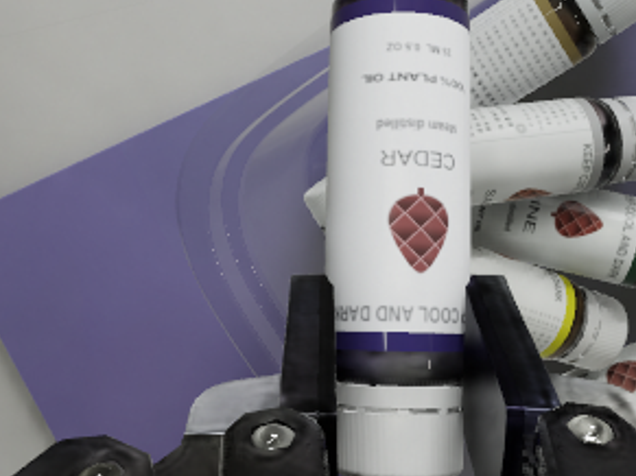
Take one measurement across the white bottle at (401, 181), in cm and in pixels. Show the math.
True size ~ 2.3 cm
Edge pixels: (325, 181), (469, 181)
Apparent size = 469 - 325 = 144 px
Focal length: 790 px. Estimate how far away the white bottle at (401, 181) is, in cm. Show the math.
Distance = focal length * true size / apparent size = 790 * 2.3 / 144 = 12.6 cm
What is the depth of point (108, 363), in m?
0.28
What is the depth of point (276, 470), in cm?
8.2
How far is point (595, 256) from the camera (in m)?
0.20
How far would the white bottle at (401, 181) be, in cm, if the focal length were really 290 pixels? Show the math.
Distance = focal length * true size / apparent size = 290 * 2.3 / 144 = 4.6 cm
